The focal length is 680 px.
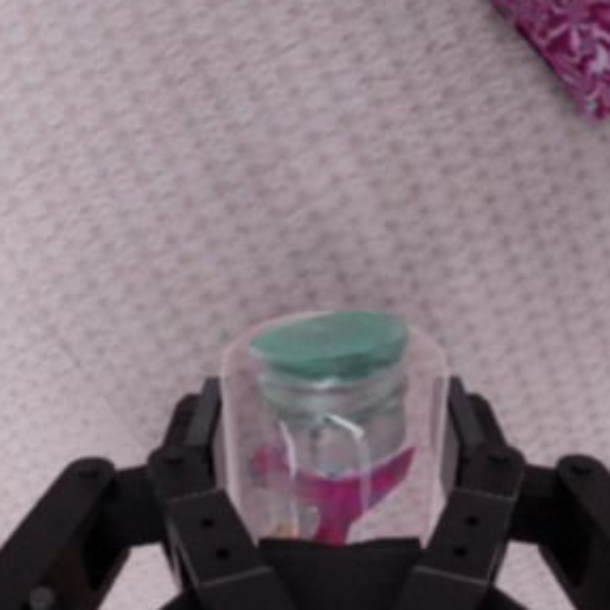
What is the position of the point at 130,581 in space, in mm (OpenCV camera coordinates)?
(-80, 127, 290)

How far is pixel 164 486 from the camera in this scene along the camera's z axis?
0.139 meters

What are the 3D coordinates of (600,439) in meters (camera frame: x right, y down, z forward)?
(0.120, 0.056, 0.259)

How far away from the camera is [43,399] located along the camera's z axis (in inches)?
9.95

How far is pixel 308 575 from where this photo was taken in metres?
0.116

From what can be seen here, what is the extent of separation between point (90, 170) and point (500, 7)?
0.144m

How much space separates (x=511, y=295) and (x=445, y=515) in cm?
13.0

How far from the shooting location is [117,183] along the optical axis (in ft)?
0.722

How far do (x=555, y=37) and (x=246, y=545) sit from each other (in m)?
0.172

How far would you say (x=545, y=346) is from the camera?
24.2 centimetres

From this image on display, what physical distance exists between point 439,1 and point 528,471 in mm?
142

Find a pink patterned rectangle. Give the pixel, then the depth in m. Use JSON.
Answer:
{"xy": [579, 1], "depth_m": 0.188}

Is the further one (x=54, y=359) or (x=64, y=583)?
(x=54, y=359)

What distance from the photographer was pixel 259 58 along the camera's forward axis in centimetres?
20.5

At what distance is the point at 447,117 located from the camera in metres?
0.211

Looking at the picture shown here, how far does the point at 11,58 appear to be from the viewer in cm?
20.3
